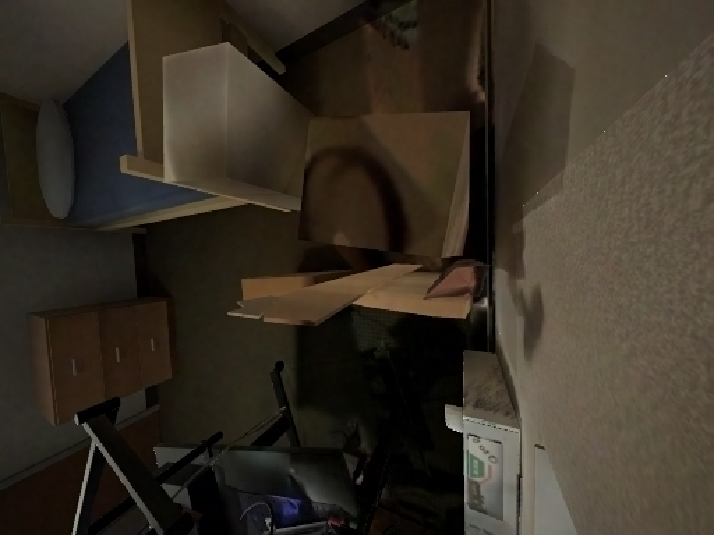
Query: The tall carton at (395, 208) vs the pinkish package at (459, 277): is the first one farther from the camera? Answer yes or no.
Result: no
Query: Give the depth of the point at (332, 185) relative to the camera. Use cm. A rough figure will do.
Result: about 25 cm
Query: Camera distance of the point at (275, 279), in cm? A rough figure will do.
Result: about 109 cm
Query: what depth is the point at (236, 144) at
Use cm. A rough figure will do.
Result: about 56 cm
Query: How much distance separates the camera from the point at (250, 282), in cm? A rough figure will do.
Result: about 117 cm
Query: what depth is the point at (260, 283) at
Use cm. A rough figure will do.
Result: about 114 cm
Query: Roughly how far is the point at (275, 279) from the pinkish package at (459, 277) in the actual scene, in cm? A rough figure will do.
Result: about 89 cm
